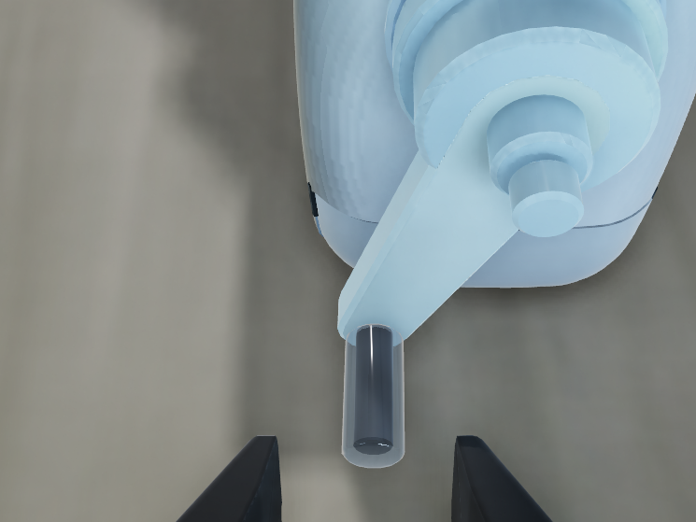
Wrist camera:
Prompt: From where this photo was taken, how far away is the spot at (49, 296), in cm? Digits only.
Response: 16.2

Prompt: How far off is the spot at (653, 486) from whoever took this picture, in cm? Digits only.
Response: 13.8

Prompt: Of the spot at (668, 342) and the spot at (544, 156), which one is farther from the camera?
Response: spot at (668, 342)

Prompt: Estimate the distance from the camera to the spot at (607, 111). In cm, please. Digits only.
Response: 9.3

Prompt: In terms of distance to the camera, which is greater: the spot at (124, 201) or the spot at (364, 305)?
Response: spot at (124, 201)

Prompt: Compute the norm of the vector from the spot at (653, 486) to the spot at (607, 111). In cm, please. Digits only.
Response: 7.2

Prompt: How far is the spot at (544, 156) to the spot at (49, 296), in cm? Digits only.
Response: 10.6

